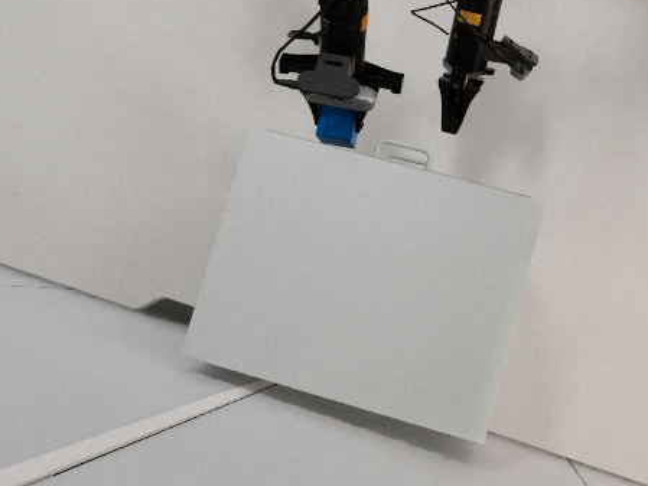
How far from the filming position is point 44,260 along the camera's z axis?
1332 millimetres

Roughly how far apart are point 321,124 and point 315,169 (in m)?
0.182

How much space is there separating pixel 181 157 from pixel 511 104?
51.1cm

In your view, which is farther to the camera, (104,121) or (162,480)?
(104,121)

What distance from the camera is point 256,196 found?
3.112 ft

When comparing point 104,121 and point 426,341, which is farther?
point 104,121

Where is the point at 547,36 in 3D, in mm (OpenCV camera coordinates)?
(338, -312, 1258)

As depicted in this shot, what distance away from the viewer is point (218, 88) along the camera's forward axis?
132.4 centimetres

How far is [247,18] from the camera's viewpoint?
133.1 cm

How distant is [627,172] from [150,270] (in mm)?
726

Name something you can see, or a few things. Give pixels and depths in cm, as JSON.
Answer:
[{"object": "white drawer cabinet", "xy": [378, 313], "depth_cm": 91.3}]

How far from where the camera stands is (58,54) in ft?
4.496

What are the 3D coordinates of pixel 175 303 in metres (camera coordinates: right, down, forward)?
(-0.283, 0.115, 1.641)

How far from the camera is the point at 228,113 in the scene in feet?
4.321

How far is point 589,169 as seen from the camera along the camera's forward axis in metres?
1.226

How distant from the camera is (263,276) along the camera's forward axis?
36.88 inches

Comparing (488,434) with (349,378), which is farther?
(488,434)

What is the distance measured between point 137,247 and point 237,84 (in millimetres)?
294
